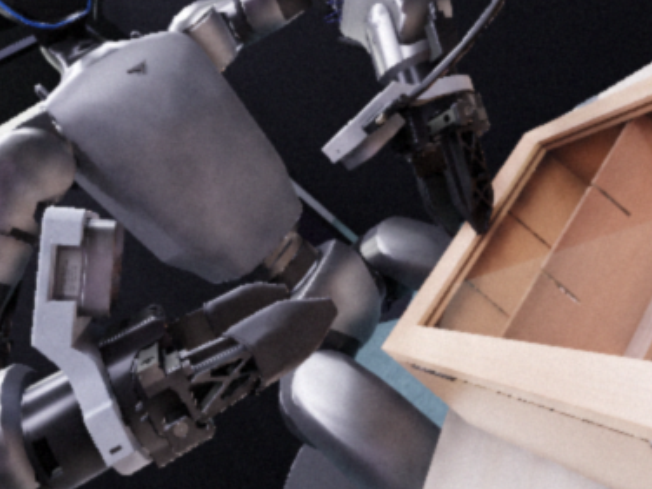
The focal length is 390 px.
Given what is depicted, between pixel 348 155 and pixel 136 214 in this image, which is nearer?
pixel 348 155

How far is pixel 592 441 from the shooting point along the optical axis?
0.630 ft

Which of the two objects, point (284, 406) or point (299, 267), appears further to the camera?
point (299, 267)

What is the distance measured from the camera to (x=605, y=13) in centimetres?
110.6

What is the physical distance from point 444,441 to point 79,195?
69.11 inches

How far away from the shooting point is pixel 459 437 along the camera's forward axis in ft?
1.047

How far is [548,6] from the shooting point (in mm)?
1132

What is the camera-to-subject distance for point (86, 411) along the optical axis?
13.6 cm

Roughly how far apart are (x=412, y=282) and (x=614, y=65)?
1.027 metres

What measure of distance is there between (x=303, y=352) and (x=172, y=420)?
60 mm

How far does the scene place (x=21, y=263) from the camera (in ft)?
0.974

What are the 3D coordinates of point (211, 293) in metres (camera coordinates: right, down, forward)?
(-0.558, 0.225, 1.737)

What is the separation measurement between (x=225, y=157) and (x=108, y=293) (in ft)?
0.958

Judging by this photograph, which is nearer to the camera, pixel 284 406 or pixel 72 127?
pixel 72 127

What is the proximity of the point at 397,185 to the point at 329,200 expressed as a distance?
42.2cm

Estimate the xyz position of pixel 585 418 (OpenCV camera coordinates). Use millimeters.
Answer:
(93, 65, 176)

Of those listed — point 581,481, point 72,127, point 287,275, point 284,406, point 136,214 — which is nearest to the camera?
point 581,481

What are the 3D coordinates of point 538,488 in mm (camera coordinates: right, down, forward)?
(112, 136, 257)

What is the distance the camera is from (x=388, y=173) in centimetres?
178.0

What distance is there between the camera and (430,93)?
0.294 meters

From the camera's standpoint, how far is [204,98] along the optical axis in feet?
1.307

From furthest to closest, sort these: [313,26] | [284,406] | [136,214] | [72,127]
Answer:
1. [313,26]
2. [284,406]
3. [136,214]
4. [72,127]

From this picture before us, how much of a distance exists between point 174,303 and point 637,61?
5.491ft
